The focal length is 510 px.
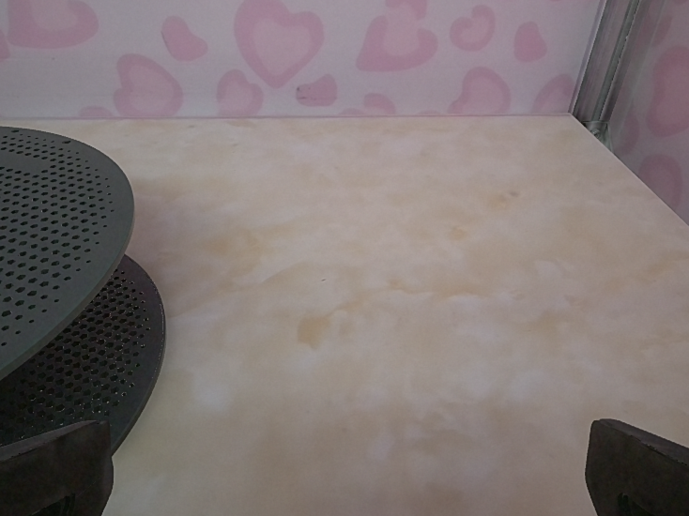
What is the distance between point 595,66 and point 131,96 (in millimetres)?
408

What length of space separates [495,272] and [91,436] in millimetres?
222

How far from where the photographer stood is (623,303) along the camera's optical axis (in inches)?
10.17

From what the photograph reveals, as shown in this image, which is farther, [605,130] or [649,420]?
[605,130]

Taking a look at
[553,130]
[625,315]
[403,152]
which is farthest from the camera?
[553,130]

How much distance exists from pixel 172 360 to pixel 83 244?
0.228 ft

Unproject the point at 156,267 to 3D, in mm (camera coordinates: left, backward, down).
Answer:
(99, -278, 5)

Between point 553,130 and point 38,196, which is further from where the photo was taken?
point 553,130

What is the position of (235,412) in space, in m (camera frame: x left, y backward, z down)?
(0.043, -0.210, 0.061)

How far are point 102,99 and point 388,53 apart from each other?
252 millimetres

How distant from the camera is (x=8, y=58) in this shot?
0.425m

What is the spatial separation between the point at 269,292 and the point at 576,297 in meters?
0.159

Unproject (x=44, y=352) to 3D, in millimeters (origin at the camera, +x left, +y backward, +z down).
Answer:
(128, -231, 40)

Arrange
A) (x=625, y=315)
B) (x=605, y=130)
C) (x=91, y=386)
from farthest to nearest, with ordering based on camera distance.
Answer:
(x=605, y=130), (x=625, y=315), (x=91, y=386)

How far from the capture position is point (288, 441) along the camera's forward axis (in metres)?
0.201

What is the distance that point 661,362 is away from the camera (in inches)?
9.01

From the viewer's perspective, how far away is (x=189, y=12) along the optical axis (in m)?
0.411

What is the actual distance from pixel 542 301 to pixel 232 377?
15.6 cm

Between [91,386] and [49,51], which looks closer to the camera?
[91,386]

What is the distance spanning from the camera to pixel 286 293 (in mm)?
264

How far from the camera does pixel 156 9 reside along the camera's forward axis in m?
0.408

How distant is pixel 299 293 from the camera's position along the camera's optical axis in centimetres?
26.4

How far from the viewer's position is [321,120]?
42.8cm
